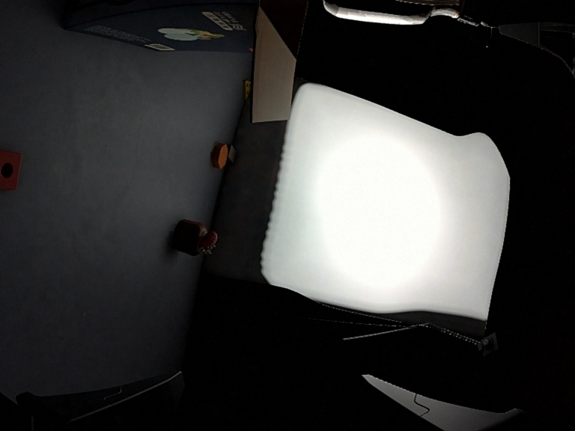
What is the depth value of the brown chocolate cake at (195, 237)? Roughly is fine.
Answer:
approximately 41 centimeters
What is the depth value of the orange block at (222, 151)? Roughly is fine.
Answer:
approximately 51 centimeters
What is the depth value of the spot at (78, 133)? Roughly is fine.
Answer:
approximately 17 centimeters
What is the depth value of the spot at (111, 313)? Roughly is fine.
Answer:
approximately 27 centimeters
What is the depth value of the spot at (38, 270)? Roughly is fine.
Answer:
approximately 15 centimeters
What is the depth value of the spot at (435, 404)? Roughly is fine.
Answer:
approximately 6 centimeters
